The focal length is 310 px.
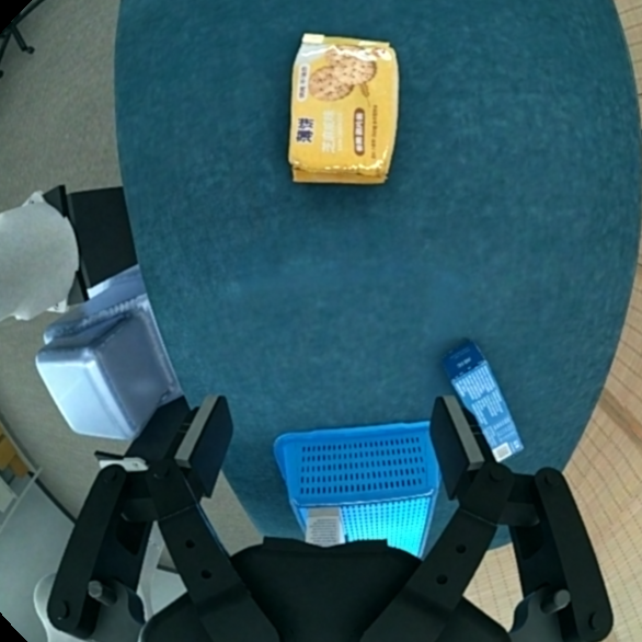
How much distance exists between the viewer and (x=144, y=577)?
1.079ft

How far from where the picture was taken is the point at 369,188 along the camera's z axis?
0.29 metres

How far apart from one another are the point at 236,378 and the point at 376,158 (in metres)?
0.31

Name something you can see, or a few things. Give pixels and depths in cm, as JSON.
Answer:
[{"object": "blue basket", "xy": [291, 458], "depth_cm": 40.8}, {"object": "yellow snack pack", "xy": [350, 149], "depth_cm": 23.1}]

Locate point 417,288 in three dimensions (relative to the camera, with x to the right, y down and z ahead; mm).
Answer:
(108, -36, 330)

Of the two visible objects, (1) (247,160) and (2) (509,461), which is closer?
(1) (247,160)

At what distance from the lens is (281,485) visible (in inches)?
19.35

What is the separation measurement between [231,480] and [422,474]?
341 millimetres

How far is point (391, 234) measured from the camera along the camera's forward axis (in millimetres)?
307

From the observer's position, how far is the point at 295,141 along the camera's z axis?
233 mm

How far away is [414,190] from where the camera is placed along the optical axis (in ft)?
0.94

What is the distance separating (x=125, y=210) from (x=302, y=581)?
0.55 m

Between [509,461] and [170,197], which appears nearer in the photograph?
[170,197]

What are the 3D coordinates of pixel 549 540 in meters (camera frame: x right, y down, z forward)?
(0.059, 0.059, 0.050)

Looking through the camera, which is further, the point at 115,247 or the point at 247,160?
the point at 115,247

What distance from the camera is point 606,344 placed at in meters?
0.34

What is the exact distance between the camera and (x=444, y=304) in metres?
0.34

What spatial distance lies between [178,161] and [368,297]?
0.27 m
